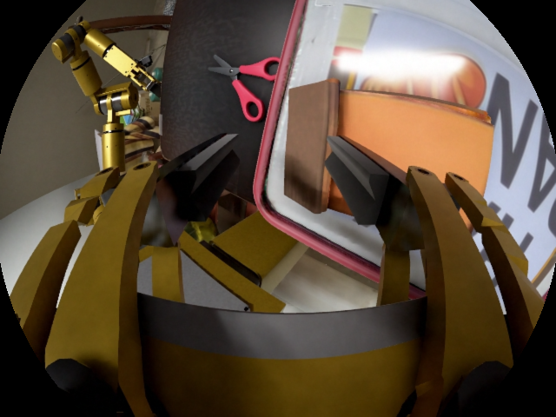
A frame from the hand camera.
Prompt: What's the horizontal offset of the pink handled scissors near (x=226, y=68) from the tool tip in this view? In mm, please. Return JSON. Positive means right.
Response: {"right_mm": -74}

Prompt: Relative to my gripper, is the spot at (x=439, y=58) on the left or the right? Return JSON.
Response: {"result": "right"}

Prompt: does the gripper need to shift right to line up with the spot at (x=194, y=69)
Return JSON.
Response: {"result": false}

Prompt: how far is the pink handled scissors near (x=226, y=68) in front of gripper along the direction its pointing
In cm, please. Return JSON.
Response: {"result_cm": 14.4}

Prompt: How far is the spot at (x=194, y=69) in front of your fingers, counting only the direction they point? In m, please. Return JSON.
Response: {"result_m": 0.193}

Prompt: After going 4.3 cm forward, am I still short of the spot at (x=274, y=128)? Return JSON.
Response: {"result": true}

